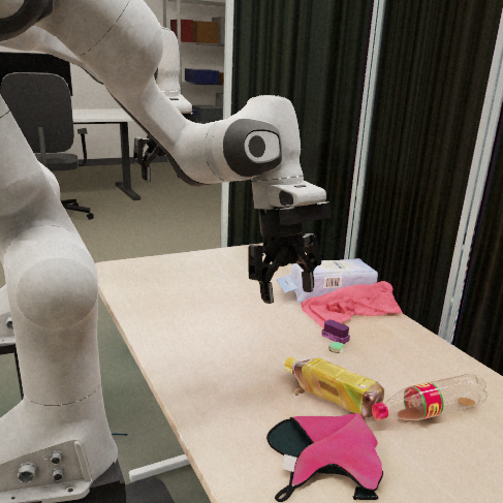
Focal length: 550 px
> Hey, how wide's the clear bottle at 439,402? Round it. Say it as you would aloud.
Six centimetres.
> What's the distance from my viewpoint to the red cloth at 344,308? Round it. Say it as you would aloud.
One hundred forty-three centimetres.
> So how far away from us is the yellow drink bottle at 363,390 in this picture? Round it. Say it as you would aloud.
One hundred three centimetres.
